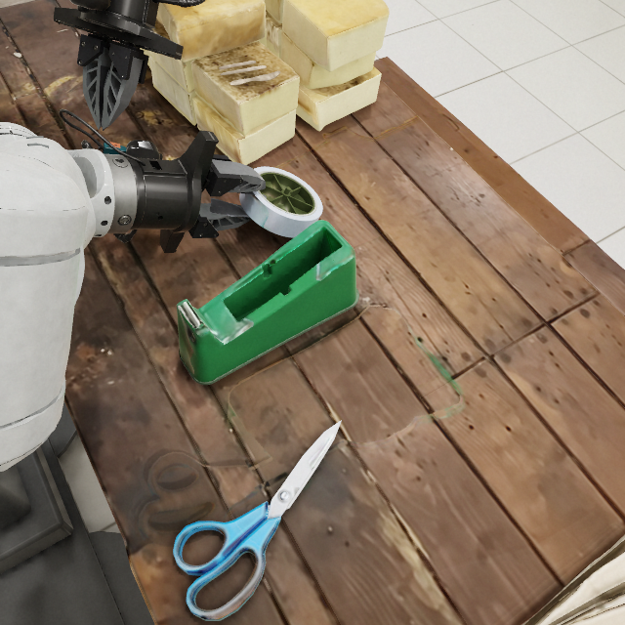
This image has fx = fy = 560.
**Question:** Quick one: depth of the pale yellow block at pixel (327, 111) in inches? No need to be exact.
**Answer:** 31

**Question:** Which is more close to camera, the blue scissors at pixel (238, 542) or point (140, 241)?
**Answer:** blue scissors at pixel (238, 542)

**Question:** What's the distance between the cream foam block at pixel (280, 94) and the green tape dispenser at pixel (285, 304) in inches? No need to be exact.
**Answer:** 13

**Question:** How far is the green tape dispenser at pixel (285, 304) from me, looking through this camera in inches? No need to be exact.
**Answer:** 22

